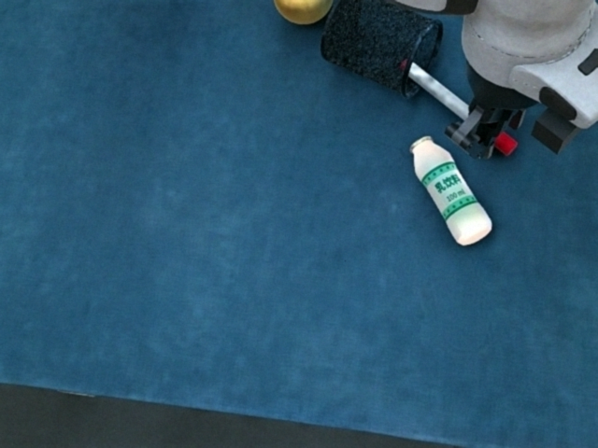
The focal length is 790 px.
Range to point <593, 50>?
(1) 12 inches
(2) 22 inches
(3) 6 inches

2

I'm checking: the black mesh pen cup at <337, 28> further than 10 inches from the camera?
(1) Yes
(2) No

1

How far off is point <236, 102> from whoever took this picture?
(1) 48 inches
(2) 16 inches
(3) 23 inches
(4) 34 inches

4

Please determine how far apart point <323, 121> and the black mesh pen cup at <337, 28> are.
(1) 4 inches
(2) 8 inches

1

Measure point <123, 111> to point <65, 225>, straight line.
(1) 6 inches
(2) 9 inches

1

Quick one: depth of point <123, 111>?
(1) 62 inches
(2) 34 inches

2

